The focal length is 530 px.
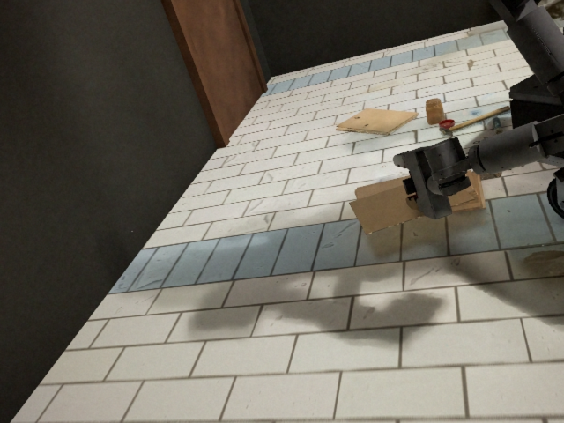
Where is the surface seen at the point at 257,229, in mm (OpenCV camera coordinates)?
(-87, 65, 1897)

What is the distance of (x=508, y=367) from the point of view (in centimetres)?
107.1

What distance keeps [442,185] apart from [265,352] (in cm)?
59.4

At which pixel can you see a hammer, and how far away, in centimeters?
(450, 134), 207.7 centimeters

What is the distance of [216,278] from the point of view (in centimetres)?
169.7

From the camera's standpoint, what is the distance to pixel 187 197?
92.48 inches

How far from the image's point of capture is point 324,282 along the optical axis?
4.937 ft

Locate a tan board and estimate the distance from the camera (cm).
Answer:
(371, 117), 249.4 cm

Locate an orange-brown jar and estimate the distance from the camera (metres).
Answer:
(436,115), 2.208 metres

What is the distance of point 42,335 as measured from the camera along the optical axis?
60.08 inches

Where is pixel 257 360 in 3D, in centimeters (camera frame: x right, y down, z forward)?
(-6.0, 37.0, 130.7)

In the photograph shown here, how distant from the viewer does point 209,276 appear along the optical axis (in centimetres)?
171.9

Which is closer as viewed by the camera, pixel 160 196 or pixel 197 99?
pixel 160 196

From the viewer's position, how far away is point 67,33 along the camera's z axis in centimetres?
181.7

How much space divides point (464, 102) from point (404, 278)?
124.2cm

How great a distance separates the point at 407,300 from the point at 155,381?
675mm

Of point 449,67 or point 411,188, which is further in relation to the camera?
point 449,67

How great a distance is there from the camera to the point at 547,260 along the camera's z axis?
1309 mm

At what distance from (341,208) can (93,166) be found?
0.878m
